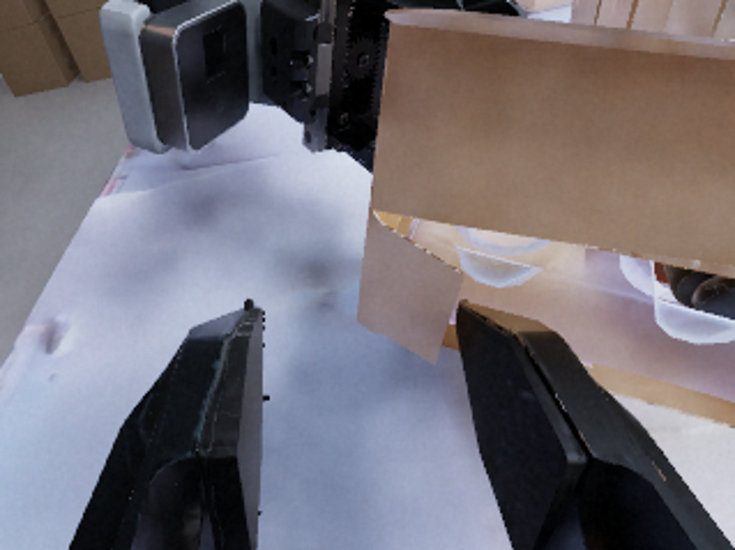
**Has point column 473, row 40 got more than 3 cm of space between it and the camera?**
yes

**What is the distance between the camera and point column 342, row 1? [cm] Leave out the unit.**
17.5

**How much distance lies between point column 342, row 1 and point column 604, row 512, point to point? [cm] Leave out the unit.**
17.2

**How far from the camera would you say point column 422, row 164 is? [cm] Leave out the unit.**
8.2

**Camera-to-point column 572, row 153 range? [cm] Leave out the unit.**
7.6

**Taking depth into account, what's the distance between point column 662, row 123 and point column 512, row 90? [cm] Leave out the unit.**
1.9

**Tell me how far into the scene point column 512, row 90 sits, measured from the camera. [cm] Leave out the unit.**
7.1

